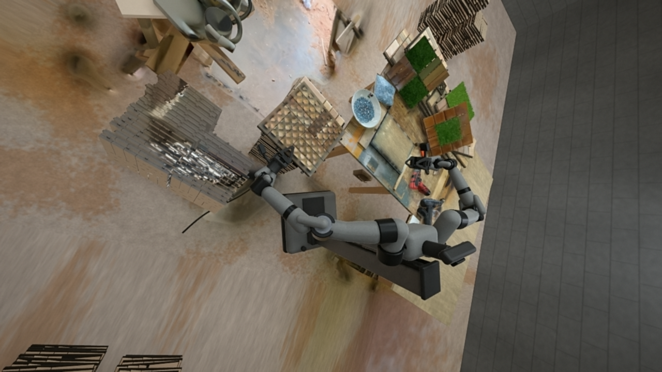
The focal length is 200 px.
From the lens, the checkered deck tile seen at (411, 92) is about 134.1 cm away.
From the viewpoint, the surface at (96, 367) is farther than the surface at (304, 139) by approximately 13.9 cm.
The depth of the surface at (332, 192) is 177.1 cm.
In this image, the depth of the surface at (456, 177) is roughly 106.5 cm.
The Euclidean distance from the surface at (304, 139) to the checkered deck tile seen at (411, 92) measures 88.7 cm.
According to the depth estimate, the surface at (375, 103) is 121.9 cm from the camera.
